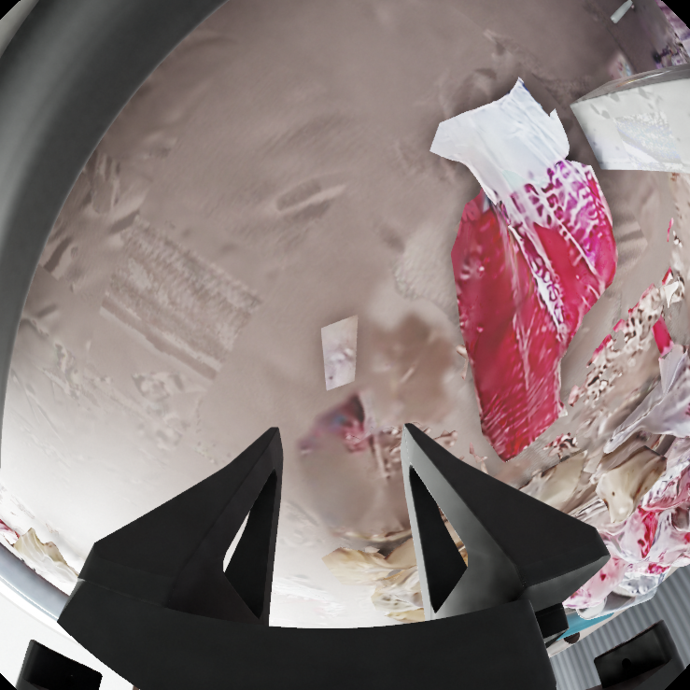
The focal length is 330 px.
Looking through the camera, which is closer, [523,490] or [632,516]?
[523,490]

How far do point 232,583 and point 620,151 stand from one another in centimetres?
26.7

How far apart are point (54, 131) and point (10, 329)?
0.119 meters

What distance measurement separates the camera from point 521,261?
0.501 feet

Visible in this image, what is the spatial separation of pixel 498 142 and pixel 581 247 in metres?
0.080

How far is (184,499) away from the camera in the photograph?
0.056 meters

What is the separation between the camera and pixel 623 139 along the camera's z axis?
0.107 m

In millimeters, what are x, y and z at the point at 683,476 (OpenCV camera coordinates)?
(451, 173, 235)

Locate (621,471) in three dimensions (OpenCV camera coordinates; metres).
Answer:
(0.269, 0.122, 0.219)

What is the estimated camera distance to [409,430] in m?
0.099

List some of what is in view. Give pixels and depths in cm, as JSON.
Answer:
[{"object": "red scrap", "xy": [532, 276], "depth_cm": 15.6}, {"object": "pale flat scrap", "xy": [345, 347], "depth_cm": 17.7}]

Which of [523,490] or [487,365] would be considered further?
[523,490]

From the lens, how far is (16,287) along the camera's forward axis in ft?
0.324

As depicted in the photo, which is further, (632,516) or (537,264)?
(632,516)

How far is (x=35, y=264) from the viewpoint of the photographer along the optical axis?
0.107 m

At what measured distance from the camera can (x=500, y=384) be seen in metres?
0.188

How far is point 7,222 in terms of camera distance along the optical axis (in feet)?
0.228

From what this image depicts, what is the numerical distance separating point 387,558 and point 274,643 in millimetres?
258
